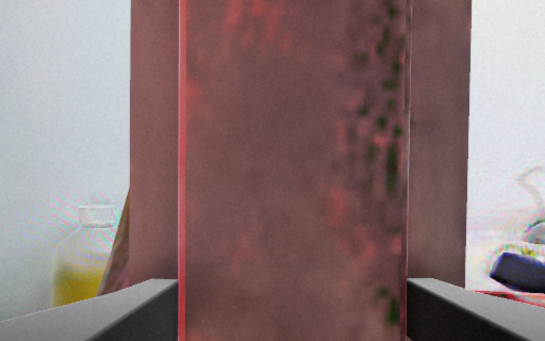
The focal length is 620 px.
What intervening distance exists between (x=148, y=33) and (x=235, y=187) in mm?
30

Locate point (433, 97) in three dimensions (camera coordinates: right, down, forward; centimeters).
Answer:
(2.8, -1.2, 10.6)

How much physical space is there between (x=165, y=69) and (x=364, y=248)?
4.5cm

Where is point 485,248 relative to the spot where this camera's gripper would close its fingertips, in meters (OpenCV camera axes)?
(0.328, 0.096, 0.833)

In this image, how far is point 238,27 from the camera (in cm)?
10.1

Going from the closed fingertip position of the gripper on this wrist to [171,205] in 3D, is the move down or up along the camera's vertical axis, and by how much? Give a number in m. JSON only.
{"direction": "up", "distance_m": 0.020}

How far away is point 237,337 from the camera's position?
10.3cm

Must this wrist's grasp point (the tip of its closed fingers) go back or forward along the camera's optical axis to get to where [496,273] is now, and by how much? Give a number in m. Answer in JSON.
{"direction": "forward", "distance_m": 0.703}

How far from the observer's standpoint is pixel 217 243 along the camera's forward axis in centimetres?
10.2

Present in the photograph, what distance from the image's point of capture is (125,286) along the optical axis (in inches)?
8.81

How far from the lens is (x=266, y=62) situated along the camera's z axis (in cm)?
10.1

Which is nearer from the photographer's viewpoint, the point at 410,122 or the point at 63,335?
the point at 63,335

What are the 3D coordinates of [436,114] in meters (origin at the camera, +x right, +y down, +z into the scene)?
(0.028, -0.010, 0.106)

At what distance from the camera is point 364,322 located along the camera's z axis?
0.103m

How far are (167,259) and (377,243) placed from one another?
0.116 ft

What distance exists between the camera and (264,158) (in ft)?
0.333

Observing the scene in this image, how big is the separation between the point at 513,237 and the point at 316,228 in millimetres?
966

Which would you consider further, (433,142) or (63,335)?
(433,142)

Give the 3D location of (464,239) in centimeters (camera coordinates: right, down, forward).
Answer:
(3.4, 1.2, 10.8)

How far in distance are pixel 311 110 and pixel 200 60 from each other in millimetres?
20

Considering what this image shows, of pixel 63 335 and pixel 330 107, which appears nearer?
pixel 63 335

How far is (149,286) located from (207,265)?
0.40 inches

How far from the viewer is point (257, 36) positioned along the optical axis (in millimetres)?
101

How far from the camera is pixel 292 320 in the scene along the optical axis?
103 mm

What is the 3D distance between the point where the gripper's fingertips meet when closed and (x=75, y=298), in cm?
83.5
